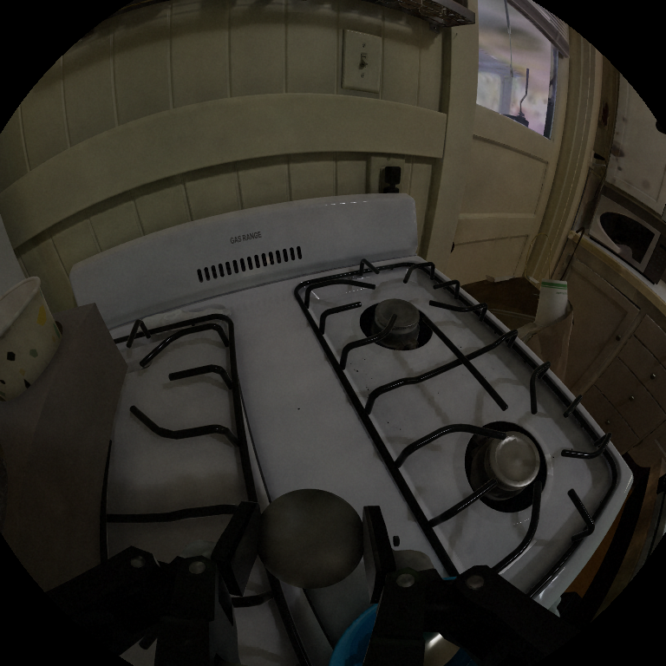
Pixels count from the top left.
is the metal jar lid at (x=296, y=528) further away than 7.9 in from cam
No.
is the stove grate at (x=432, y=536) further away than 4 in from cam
Yes.
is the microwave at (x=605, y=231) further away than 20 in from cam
Yes.
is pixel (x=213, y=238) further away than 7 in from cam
Yes.
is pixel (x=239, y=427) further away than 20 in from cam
No.
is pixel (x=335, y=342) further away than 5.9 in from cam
Yes.
